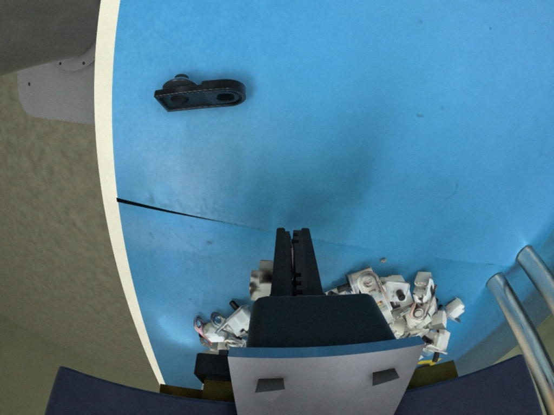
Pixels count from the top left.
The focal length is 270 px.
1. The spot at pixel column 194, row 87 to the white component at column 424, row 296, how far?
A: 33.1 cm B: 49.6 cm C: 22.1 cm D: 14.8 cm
C
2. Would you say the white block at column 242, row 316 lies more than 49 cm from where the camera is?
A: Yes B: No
B
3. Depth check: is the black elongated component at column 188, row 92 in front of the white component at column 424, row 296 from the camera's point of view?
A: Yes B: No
A
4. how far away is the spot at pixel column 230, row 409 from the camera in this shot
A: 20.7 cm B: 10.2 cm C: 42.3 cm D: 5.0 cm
D
